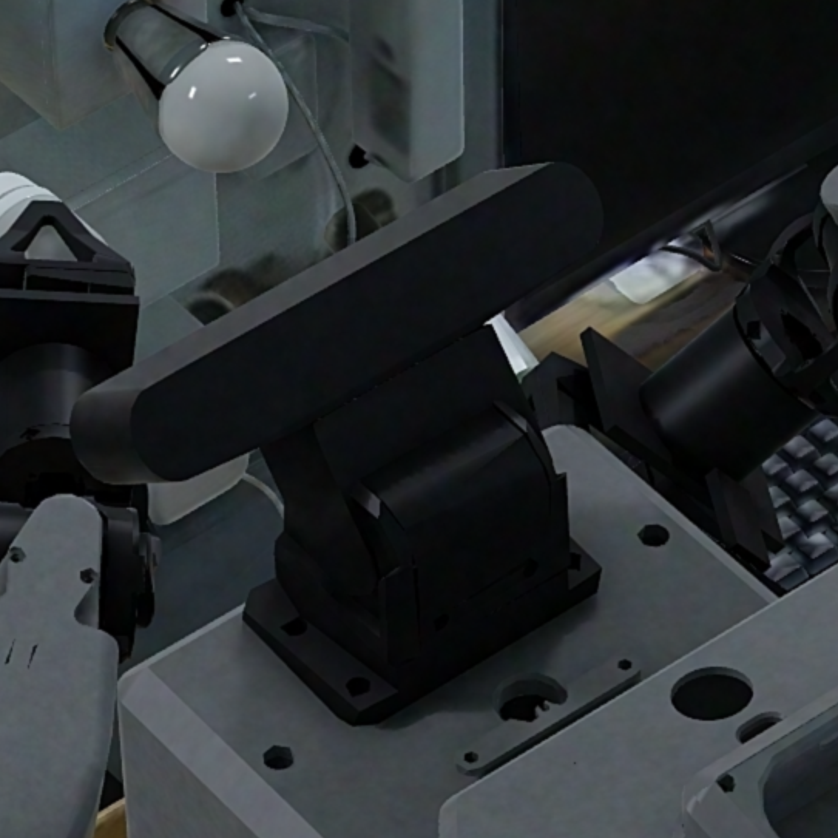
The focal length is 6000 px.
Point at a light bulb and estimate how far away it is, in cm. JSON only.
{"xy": [206, 65], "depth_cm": 263.2}
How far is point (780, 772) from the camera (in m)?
1.651
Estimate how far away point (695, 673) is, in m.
1.732
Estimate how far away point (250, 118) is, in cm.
262.9
